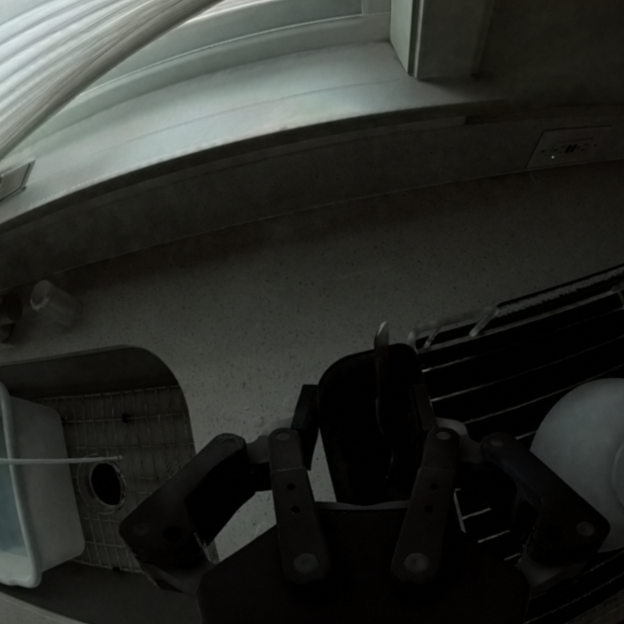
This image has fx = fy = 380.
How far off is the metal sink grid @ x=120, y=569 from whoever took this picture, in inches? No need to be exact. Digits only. 22
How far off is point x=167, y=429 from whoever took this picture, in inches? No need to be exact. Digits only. 26
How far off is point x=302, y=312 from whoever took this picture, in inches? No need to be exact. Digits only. 16
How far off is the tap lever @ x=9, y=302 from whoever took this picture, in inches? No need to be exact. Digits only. 17
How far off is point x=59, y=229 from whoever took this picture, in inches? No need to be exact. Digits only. 16
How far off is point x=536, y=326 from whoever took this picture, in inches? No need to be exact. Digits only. 13
